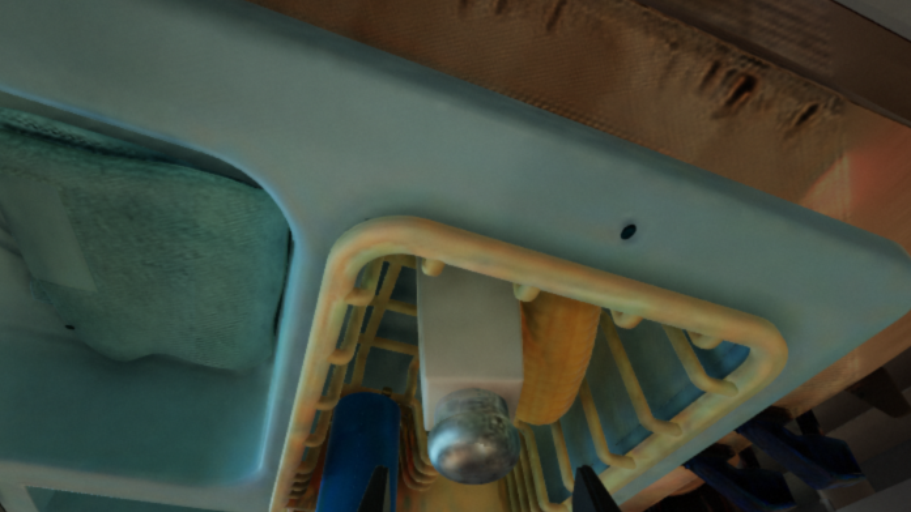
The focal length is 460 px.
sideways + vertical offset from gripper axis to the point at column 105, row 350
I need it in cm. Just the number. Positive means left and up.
16.3, -2.5
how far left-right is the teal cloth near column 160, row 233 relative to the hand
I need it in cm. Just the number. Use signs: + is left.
10.9
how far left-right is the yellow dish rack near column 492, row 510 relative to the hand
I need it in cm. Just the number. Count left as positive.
-1.8
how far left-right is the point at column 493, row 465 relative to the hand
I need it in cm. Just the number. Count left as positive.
-0.4
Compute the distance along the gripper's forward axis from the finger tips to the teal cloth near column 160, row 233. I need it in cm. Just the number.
8.1
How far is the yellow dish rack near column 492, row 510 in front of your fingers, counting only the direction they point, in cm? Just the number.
8.9
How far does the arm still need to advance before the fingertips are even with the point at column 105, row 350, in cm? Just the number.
10.8
